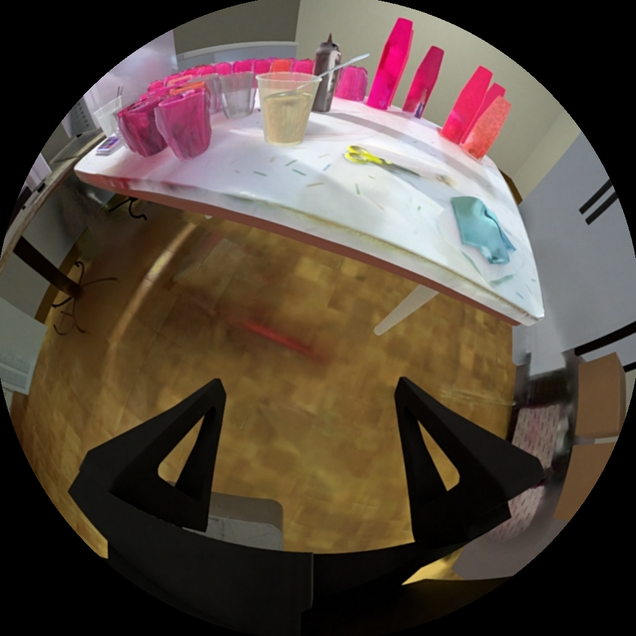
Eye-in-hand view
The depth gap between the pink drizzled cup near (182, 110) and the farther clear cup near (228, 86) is 3 inches.
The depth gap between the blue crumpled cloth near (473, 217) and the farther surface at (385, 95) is 6 inches.
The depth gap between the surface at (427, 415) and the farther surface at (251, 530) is 14 inches.
